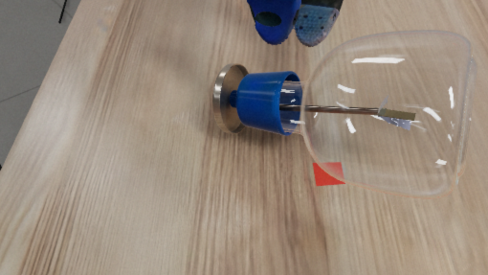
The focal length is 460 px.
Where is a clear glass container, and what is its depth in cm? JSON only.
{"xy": [378, 98], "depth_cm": 23.6}
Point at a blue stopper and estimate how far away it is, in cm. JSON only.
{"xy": [232, 101], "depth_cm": 30.9}
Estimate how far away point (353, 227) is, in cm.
28.3
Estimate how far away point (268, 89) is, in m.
0.285
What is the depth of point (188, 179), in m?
0.298
